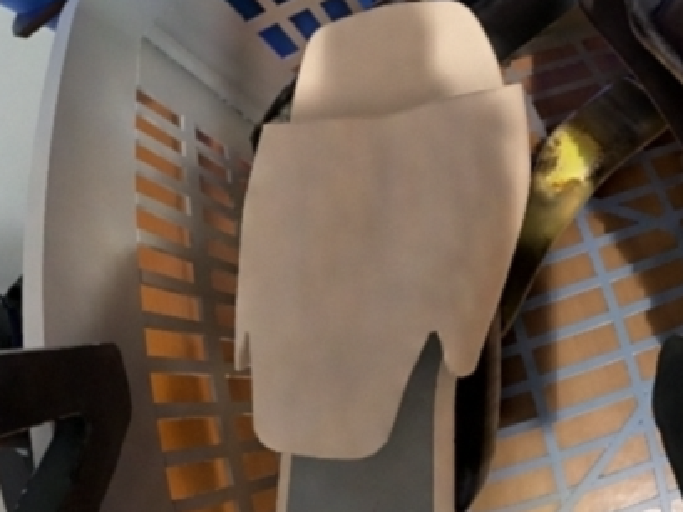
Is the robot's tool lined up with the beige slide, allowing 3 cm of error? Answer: yes
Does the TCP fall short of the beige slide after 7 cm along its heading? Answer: no
